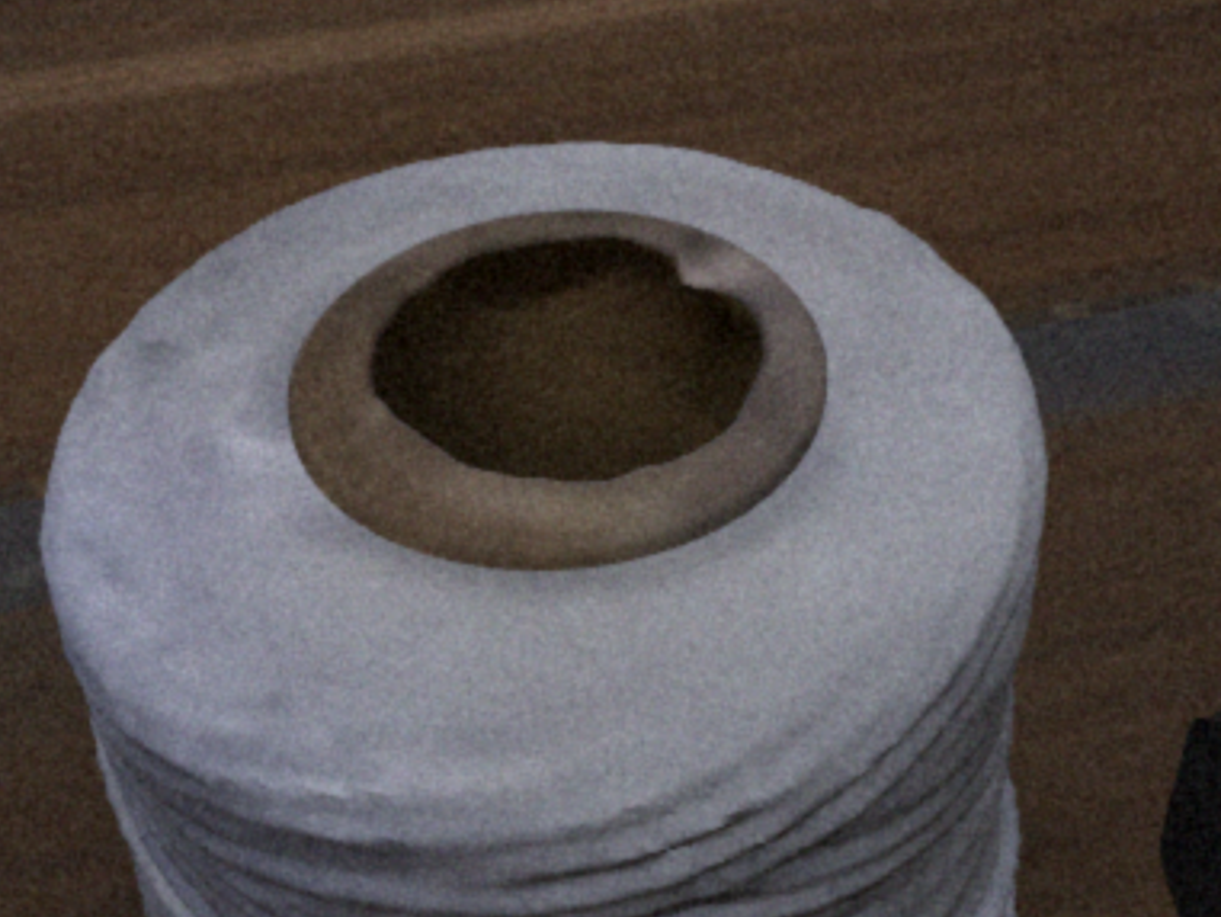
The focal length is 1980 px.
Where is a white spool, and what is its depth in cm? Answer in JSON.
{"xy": [447, 530], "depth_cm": 8.7}
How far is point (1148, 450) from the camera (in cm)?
23.3
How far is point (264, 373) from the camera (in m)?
0.098
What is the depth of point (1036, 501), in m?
0.092
